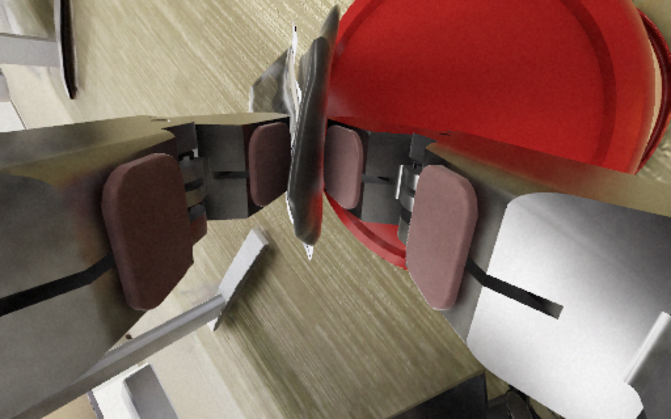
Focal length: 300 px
Input: In the actual world, the point at [227, 376] is how far from the trash bag near [309, 183], in inches? Tell me briefly.
Output: As the crow flies, the point at [227, 376] to the trash bag near [309, 183] is 60.2 in.
Input: In the actual world, the point at [198, 94] is how far from the point at [376, 197], in inches? Tell me briefly.
Output: As the crow flies, the point at [198, 94] to the point at [376, 197] is 37.7 in.
Input: In the actual world, the point at [332, 43] is how far from the point at [30, 389], in inches? Tell me briefly.
Output: As the crow flies, the point at [332, 43] to the point at [30, 389] is 4.7 in.
Input: In the actual world, the point at [448, 128] is how far from the point at [579, 136], in inches? Tell me briefly.
Output: As the crow flies, the point at [448, 128] to the point at [579, 136] is 2.4 in.
